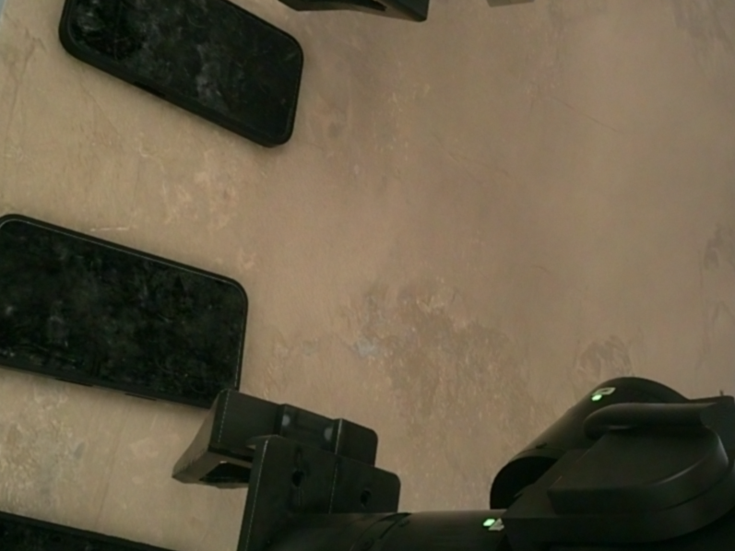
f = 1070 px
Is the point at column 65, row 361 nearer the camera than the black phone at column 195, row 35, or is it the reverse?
the point at column 65, row 361

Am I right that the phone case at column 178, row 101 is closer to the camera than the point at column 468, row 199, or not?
yes

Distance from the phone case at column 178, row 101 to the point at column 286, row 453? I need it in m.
0.293 m

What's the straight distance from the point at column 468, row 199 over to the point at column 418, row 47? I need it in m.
0.113 m

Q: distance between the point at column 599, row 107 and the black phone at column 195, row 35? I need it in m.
0.406 m

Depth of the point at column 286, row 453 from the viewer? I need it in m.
0.372 m

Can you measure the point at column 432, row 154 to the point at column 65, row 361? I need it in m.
0.323 m

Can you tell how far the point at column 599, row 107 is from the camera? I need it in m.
0.899 m

